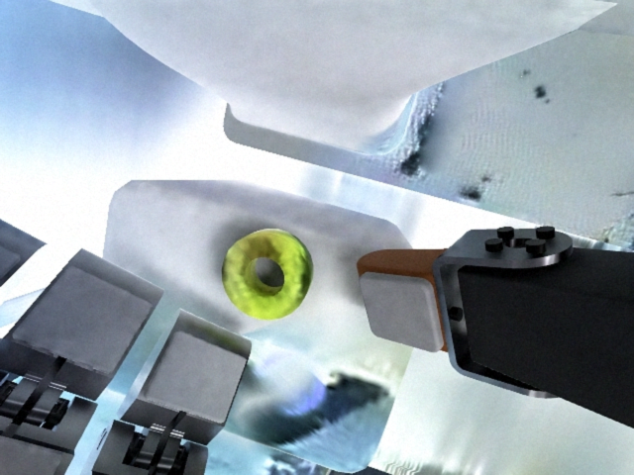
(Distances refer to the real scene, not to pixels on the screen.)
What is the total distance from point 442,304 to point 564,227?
0.194 metres

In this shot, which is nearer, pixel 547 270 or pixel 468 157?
pixel 547 270

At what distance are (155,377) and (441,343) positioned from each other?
0.273 feet

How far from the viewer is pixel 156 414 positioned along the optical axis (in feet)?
0.322

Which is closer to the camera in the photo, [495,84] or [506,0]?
[506,0]

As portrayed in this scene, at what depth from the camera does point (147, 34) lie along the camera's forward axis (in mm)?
114

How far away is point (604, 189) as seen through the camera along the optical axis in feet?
0.710

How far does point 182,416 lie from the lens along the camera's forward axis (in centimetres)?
10.2

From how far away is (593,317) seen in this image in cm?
6.0

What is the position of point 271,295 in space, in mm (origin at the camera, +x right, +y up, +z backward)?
(-16, -21, -118)

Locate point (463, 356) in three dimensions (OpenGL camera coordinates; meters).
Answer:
(0.042, -0.034, -0.094)

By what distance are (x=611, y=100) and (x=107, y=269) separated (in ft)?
0.953

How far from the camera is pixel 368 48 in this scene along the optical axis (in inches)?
3.43

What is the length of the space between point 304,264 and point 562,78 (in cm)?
21.8

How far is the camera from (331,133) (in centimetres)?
21.7

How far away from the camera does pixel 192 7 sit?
91 millimetres

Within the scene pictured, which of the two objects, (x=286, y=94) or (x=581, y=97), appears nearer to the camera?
(x=286, y=94)
